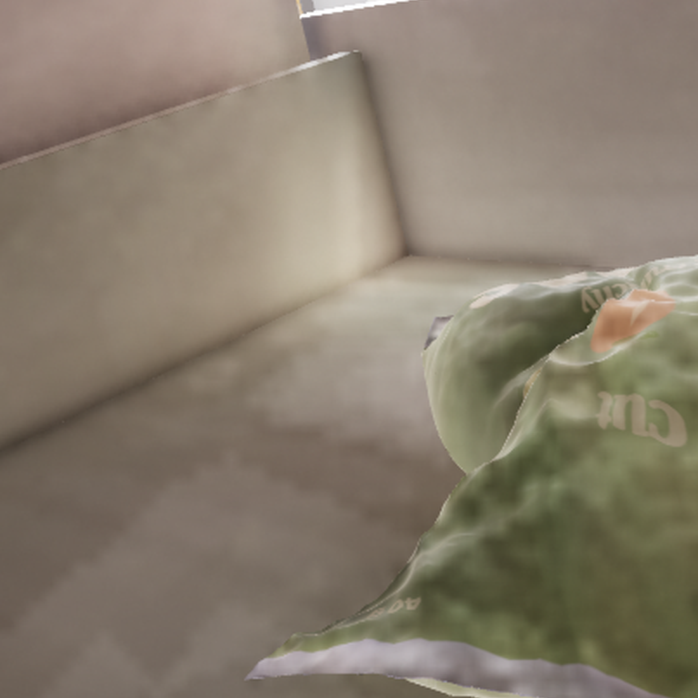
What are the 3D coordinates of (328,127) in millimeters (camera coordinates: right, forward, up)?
(-9, 586, 100)

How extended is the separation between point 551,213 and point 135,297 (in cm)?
17.6

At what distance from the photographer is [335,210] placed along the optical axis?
59.3 cm

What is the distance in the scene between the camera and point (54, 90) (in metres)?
0.530

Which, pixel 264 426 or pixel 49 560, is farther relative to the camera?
pixel 264 426

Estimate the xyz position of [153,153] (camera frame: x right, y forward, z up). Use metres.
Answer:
(-0.079, 0.528, 0.080)

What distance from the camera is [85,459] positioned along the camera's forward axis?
1.532 feet

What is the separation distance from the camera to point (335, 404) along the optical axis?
0.459 metres

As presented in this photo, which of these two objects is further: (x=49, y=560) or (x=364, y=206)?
(x=364, y=206)

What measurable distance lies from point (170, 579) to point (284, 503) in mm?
45

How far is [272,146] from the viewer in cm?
56.7

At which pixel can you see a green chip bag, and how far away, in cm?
(665, 484), 22.5 cm

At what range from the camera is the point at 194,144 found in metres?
0.541

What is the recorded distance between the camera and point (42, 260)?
502mm

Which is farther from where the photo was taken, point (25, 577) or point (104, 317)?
point (104, 317)

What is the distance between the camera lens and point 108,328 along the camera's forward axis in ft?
1.715

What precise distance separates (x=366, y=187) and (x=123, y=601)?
29.4 centimetres

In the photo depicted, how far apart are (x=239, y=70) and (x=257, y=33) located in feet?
0.064
